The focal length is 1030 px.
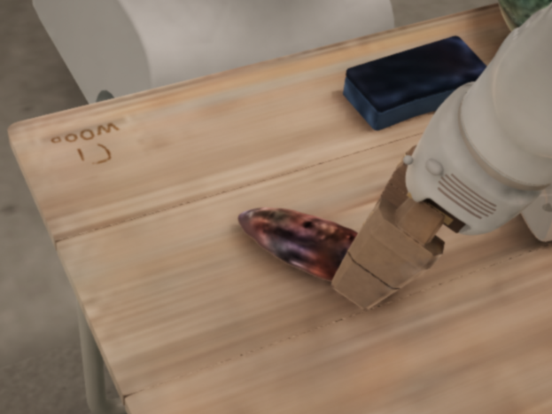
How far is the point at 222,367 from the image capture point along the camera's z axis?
723 millimetres

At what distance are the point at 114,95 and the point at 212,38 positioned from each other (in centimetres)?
18.3

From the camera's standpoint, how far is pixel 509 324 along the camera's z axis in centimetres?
77.0

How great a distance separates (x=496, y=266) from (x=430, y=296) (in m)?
0.07

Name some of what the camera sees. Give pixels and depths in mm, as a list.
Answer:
- dark blue block (404, 78): 918 mm

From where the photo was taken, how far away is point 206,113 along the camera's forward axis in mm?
912

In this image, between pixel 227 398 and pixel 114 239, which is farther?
pixel 114 239

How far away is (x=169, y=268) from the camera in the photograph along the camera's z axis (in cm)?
78.3

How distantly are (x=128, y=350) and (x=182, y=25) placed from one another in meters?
0.60

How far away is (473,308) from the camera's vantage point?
77.7 centimetres

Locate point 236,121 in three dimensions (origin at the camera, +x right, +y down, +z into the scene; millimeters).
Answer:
(-35, -75, 907)

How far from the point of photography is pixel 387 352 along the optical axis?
0.74 metres

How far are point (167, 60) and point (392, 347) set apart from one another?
0.59 meters

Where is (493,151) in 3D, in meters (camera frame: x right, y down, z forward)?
(0.128, -0.033, 0.606)

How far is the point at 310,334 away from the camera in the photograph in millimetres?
749

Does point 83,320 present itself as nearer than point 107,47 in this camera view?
Yes

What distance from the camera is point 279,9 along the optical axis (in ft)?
4.07

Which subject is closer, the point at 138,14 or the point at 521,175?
the point at 521,175
